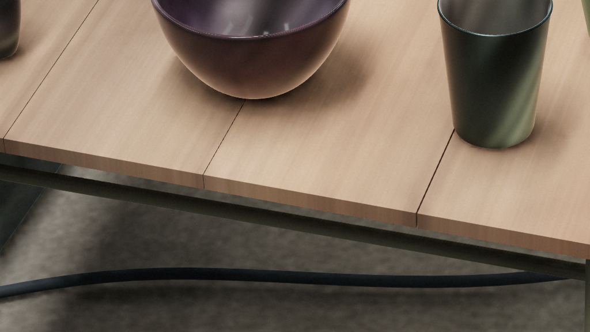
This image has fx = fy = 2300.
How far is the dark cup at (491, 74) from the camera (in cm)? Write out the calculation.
Actual span ≈ 6.2 cm
Edges: (446, 74), (541, 74)
Span in the image = 541 - 446 = 95 px
Distance = focal length * actual span / span in the image = 2300 * 6.2 / 95 = 150.1 cm
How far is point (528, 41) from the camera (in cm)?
148.7
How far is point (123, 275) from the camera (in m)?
2.141
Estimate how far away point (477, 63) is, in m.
1.495
